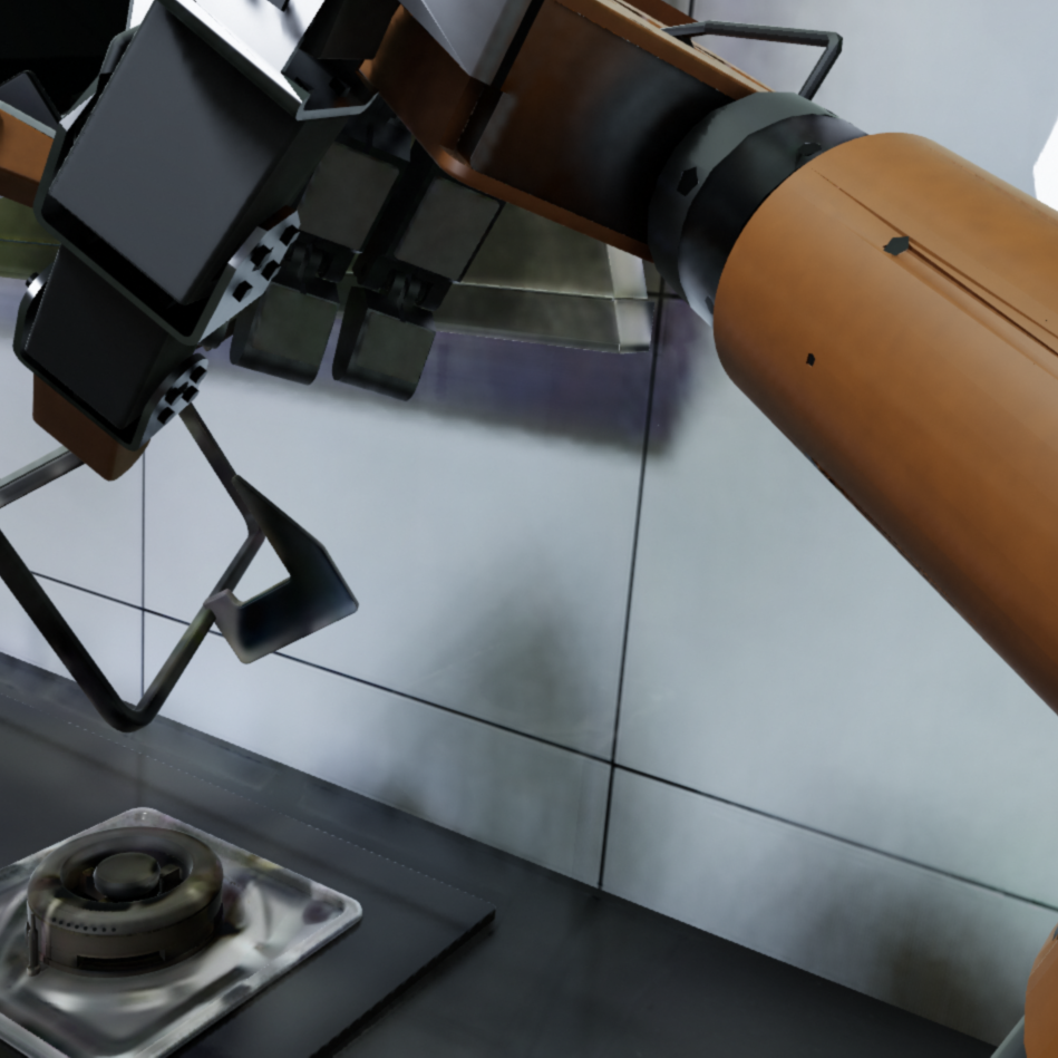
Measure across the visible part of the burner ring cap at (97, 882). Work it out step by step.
Actual size ≈ 10.6 cm
Endpoints: (26, 891), (222, 869)
Size in the image = √((222 - 26)² + (891 - 869)²) = 197 px
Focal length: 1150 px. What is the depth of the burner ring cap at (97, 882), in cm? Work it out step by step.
Distance from the camera = focal length · actual size / size in the image = 1150 · 10.6 / 197 = 61.9 cm
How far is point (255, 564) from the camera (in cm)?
89.9
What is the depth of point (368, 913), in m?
0.705
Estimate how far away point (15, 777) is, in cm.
84.1
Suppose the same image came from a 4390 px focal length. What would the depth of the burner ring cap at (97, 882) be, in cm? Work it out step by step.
Distance from the camera = focal length · actual size / size in the image = 4390 · 10.6 / 197 = 236.2 cm
